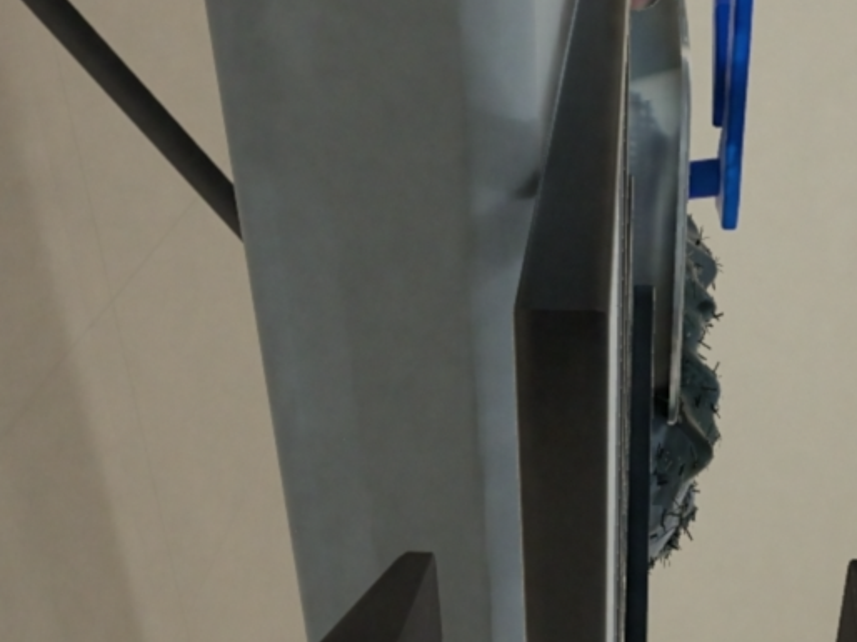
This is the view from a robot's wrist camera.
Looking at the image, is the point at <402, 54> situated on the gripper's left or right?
Left.

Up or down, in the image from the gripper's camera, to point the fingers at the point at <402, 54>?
Up.

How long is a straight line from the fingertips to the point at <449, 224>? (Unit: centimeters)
5.7 cm.

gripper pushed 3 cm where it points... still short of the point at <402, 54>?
Yes.

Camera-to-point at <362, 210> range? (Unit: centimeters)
15.7 cm.

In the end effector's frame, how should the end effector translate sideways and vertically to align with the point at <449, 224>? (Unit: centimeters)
Left by 2.4 cm, up by 1.6 cm.

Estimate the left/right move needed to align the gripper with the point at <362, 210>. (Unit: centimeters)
Left by 3.6 cm.

